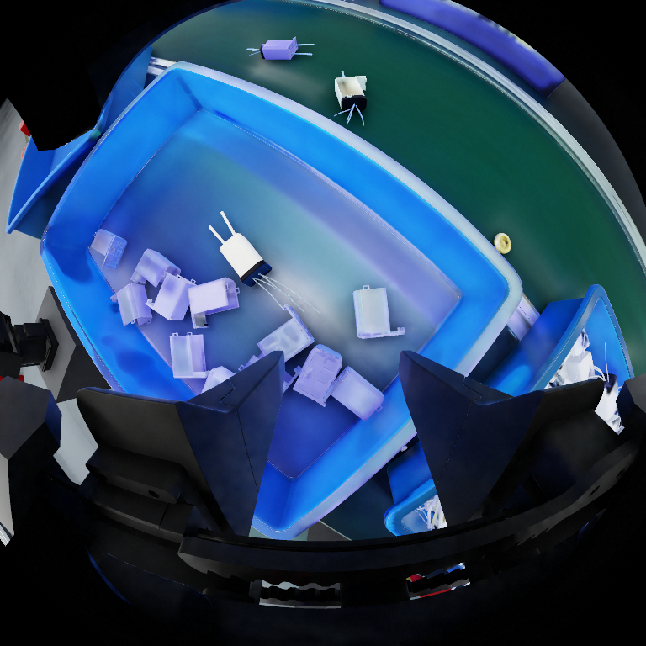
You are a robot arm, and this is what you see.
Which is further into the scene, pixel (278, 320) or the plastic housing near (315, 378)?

Pixel (278, 320)

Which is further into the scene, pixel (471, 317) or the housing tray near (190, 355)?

The housing tray near (190, 355)

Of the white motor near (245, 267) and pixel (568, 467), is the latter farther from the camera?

No

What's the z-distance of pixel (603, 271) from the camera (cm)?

22.5 cm

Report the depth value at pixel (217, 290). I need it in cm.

22.1 cm

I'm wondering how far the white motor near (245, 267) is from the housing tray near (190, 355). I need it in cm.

9.4 cm

